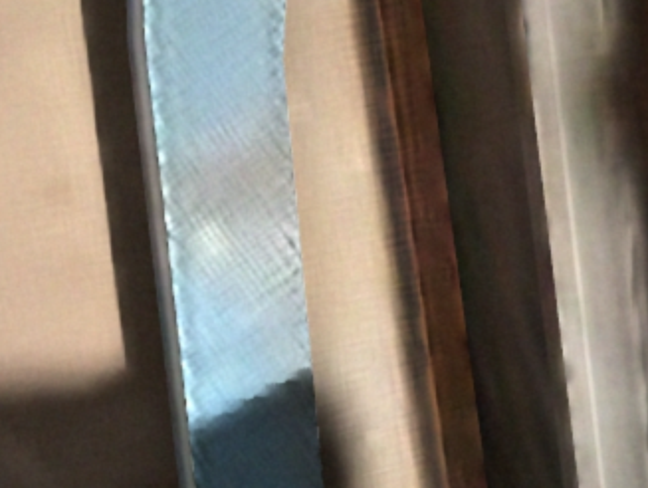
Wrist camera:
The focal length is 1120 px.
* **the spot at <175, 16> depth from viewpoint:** 0.101 meters
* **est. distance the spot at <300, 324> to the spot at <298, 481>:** 0.016 meters
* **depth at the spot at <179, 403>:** 0.111 meters
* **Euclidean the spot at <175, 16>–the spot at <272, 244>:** 0.023 meters
